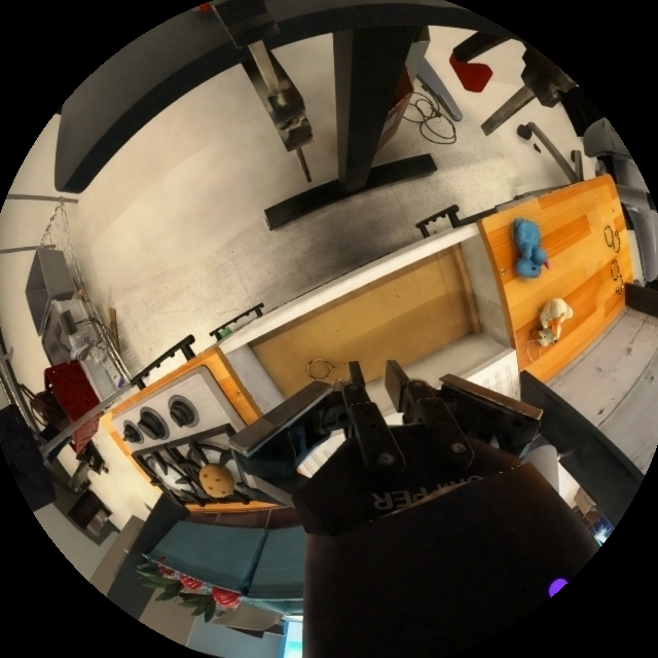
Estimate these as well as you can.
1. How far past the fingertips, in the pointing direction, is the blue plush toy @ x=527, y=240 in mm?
43
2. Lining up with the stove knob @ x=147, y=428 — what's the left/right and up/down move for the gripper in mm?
left by 289, down by 129
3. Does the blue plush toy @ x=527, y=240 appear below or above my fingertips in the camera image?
Above.
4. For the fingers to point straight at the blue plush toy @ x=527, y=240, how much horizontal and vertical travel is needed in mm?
right by 180, up by 118
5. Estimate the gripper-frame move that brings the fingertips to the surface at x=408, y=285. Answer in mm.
right by 77, up by 52, forward by 157
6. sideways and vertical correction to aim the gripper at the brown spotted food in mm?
left by 182, down by 178
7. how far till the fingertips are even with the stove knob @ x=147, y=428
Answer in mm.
57
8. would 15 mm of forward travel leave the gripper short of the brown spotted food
Yep.
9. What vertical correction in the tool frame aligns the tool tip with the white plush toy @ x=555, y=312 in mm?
up by 44
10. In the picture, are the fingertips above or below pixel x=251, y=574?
Above.
